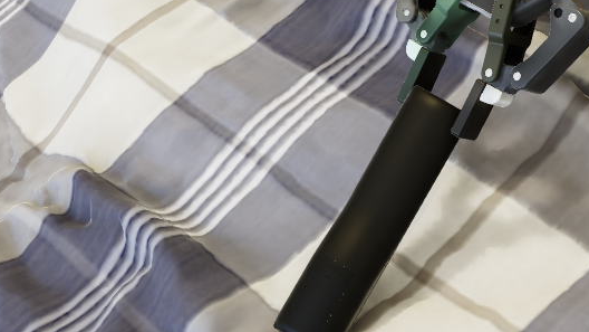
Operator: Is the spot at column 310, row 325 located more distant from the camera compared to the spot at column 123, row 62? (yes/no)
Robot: no
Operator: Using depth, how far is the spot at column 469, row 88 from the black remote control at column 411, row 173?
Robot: 14.1 centimeters
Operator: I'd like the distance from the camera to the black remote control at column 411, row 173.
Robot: 88.4 centimeters
